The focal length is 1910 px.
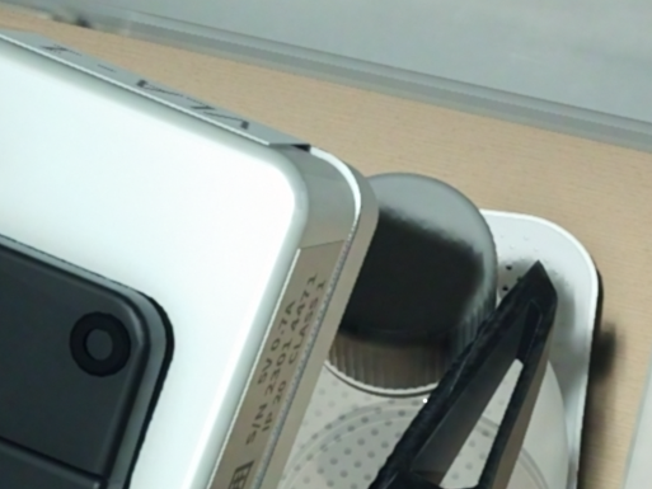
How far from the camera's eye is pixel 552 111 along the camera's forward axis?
1.913 feet

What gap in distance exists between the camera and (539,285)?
0.29 m

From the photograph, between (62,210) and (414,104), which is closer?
(62,210)

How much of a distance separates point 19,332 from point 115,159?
0.02 m

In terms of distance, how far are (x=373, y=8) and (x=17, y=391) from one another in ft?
1.38

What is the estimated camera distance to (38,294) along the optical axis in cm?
15.7

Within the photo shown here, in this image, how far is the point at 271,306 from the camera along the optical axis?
0.525 ft

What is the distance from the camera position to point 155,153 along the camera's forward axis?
162 millimetres

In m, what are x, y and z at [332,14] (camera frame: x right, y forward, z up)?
(0.002, 0.576, 0.069)

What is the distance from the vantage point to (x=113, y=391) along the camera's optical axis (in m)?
0.15

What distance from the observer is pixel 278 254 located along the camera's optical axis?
159 millimetres

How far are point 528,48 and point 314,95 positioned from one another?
0.07 meters

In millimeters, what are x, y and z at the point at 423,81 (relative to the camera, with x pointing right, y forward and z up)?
(30, 590, 50)

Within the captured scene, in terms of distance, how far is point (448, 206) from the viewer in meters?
0.28

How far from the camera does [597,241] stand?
1.850 ft

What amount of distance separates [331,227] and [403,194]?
12.1cm

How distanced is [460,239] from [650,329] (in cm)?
27.8

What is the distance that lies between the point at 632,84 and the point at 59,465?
42.6 centimetres

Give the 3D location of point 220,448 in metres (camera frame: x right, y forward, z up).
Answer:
(-0.009, 0.162, -0.017)
